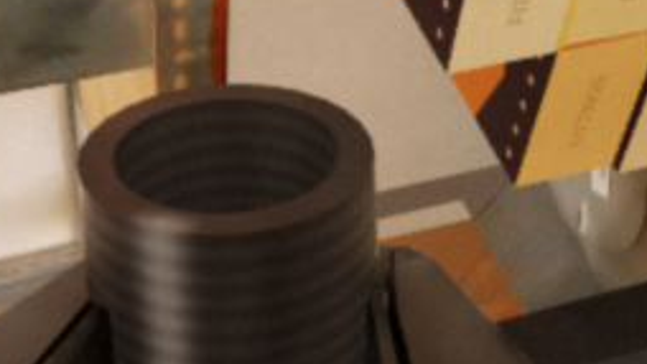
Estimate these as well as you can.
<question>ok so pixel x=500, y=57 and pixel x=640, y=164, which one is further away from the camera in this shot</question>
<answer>pixel x=640, y=164</answer>
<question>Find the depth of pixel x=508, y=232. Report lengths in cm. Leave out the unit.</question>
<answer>124.5</answer>
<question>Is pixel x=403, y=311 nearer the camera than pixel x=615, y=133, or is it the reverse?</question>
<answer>pixel x=403, y=311</answer>
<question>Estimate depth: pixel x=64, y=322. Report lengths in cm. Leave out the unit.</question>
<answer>7.7</answer>
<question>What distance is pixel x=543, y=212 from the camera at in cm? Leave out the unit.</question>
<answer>126.8</answer>
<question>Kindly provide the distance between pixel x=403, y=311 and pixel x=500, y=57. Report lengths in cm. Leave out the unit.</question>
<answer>78.5</answer>
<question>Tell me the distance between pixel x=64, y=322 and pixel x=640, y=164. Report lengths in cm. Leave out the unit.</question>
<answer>95.8</answer>
